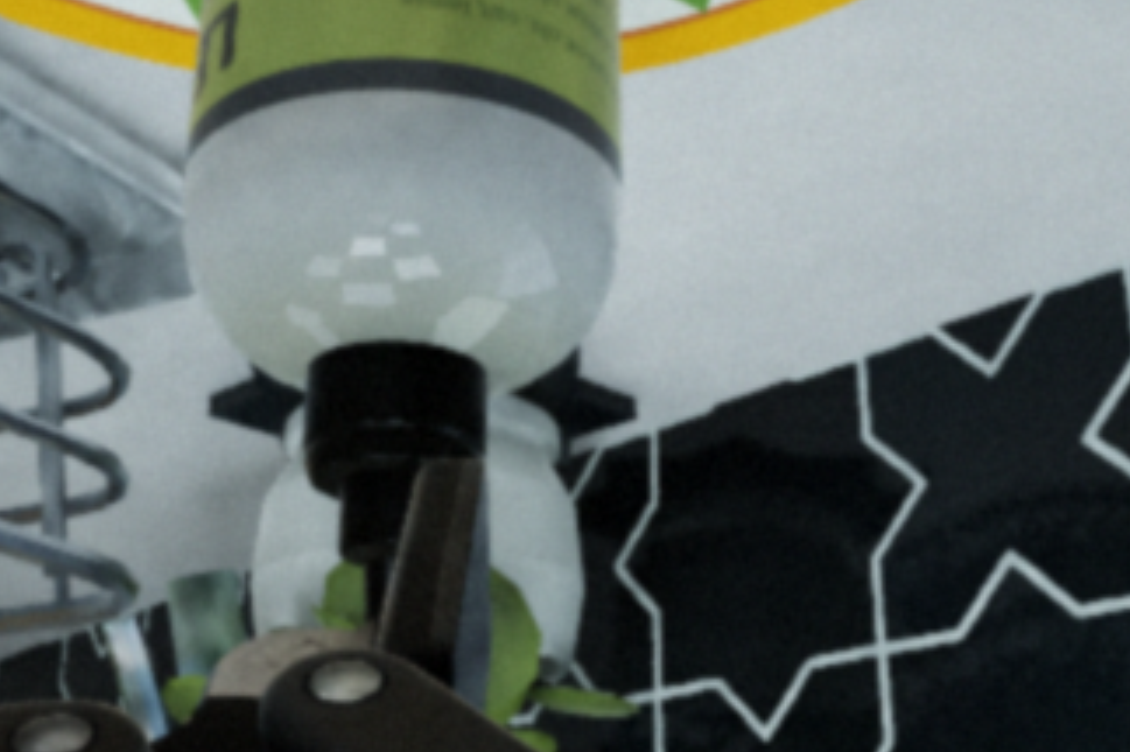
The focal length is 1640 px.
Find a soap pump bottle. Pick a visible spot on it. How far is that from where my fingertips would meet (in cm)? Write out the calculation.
Where the fingertips would meet: pixel (911, 510), depth ≈ 16.9 cm
Soap pump bottle: pixel (477, 183), depth ≈ 22.5 cm
Forward = object depth − fingertip depth = 22.5 − 16.9 = 5.6 cm
Right of the fingertips ≈ -4.7 cm
Down from the fingertips ≈ -3.9 cm
Total distance = √(forward² + right² + down²) = √(5.6² + (-4.7)² + (-3.9)²) = 8.3 cm
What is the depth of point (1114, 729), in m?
0.477
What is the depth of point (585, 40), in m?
0.247
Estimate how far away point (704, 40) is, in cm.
35.7
